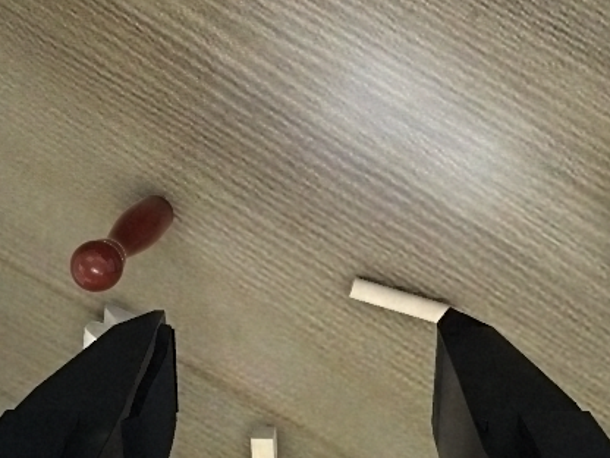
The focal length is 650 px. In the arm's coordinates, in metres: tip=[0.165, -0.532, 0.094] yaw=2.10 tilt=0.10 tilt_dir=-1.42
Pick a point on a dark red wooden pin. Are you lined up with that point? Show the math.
Dark red wooden pin: at (90, 269)
Spot straight below the gripper: (334, 186)
Offset right in the image ≈ -0.077 m
Offset up in the image ≈ -0.012 m
Image right, in the arm's axes = (cos(yaw), sin(yaw)) = (cos(2.10), sin(2.10)) = (-0.505, 0.863)
Image up, in the arm's axes = (-sin(yaw), cos(yaw)) = (-0.863, -0.505)
Move = offset right × image right + offset up × image up = -0.077 × (-0.505, 0.863) + (-0.012) × (-0.863, -0.505) = (0.049, -0.060) m
Goal = tip + move = (0.165, -0.532) + (0.049, -0.060) = (0.214, -0.592) m
Distance to move = √(0.049² + (-0.060)²) = 0.077 m
Lined up (within 0.02 m)? 0.077 ≥ 0.02, so no
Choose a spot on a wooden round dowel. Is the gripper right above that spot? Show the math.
Wooden round dowel: at (434, 310)
Spot straight below the gripper: (334, 186)
Offset right in the image ≈ 0.043 m
Offset up in the image ≈ -0.051 m
Image right, in the arm's axes = (cos(yaw), sin(yaw)) = (cos(2.10), sin(2.10)) = (-0.505, 0.863)
Image up, in the arm's axes = (-sin(yaw), cos(yaw)) = (-0.863, -0.505)
Move = offset right × image right + offset up × image up = 0.043 × (-0.505, 0.863) + (-0.051) × (-0.863, -0.505) = (0.022, 0.063) m
Goal = tip + move = (0.165, -0.532) + (0.022, 0.063) = (0.187, -0.469) m
Distance to move = √(0.022² + 0.063²) = 0.067 m
Lined up (within 0.02 m)? 0.067 ≥ 0.02, so no
